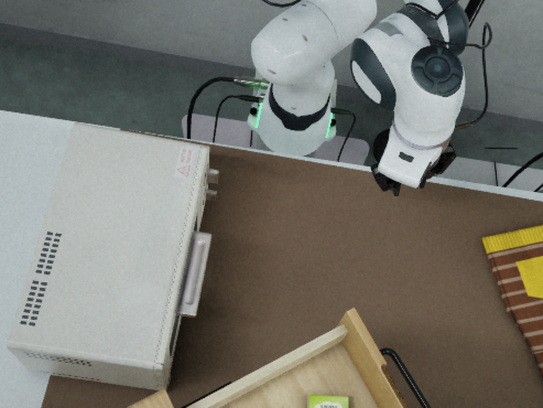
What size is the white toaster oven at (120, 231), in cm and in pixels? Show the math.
True size ≈ 38.6 cm
Endpoints: (91, 380), (140, 133)
Apparent size = sqrt((140 - 91)^2 + (380 - 133)^2) = 252 px
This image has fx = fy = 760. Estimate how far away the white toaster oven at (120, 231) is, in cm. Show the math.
Distance = focal length * true size / apparent size = 760 * 38.6 / 252 = 116.4 cm
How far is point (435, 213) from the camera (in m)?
1.469
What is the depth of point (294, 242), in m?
1.395
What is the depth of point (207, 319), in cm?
130.9
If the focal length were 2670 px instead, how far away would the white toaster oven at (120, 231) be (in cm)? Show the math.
Distance = focal length * true size / apparent size = 2670 * 38.6 / 252 = 409.0 cm
